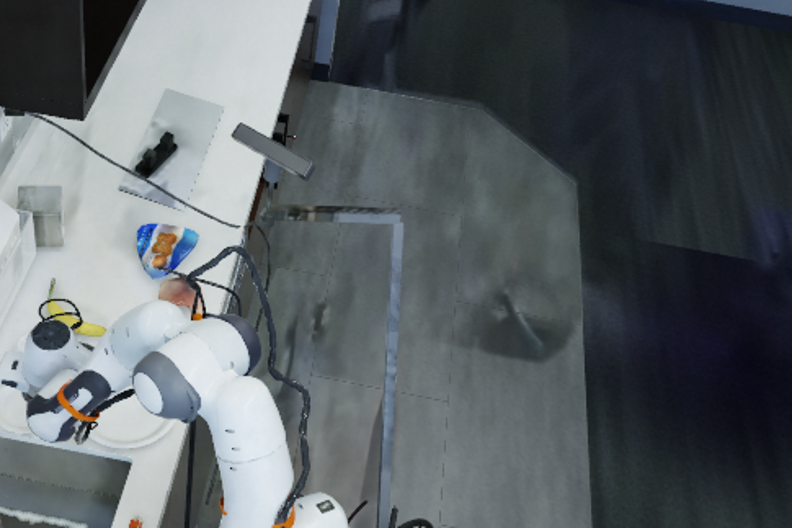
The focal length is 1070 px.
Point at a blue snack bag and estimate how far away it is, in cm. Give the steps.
Position in the image: (173, 246)
Opposite edges: (137, 251), (192, 251)
Size in pixels = 192 - 137 = 55 px
Physical size ≈ 13.5 cm
Distance from the camera = focal length * physical size / size in pixels = 1070 * 13.5 / 55 = 262.6 cm
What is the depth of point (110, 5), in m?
2.309
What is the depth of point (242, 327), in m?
1.697
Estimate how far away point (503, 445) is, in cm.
342.1
